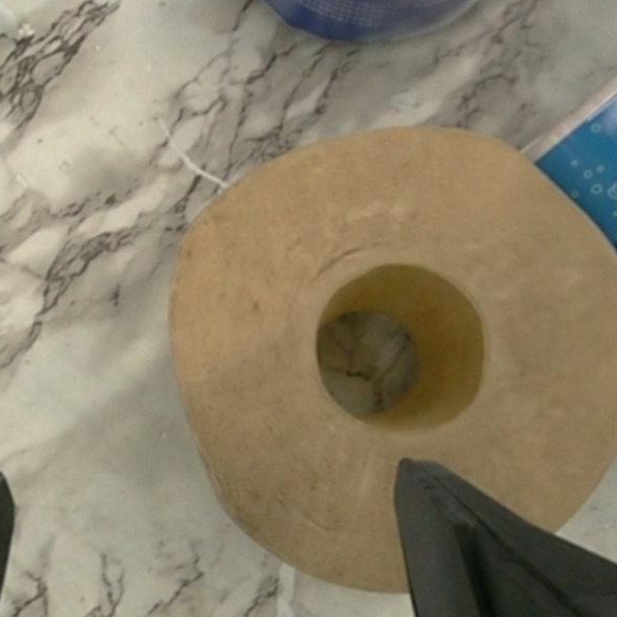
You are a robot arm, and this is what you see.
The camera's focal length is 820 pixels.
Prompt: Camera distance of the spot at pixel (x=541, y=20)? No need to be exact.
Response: Approx. 0.32m.

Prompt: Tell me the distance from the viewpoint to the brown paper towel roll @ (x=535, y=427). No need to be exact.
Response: Approx. 0.20m.

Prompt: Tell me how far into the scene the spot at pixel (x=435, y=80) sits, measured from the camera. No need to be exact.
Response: Approx. 0.31m.

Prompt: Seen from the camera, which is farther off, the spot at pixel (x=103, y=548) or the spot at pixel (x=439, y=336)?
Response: The spot at pixel (x=103, y=548).

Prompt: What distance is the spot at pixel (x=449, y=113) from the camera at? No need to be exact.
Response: Approx. 0.31m.

